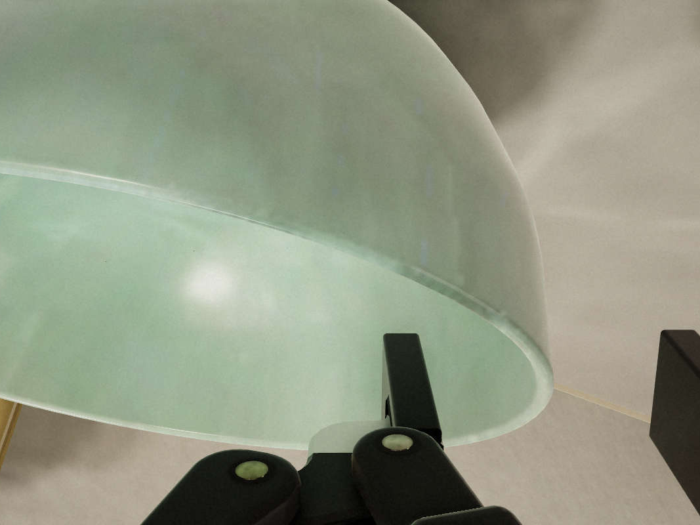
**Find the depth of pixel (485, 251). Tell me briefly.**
Around 130 mm.

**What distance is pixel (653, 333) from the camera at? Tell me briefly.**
Pixel (653, 333) sits about 332 mm away.

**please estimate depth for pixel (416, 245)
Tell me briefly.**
119 mm.

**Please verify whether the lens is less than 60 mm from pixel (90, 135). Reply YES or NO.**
NO.

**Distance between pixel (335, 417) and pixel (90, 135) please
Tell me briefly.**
The distance is about 136 mm.

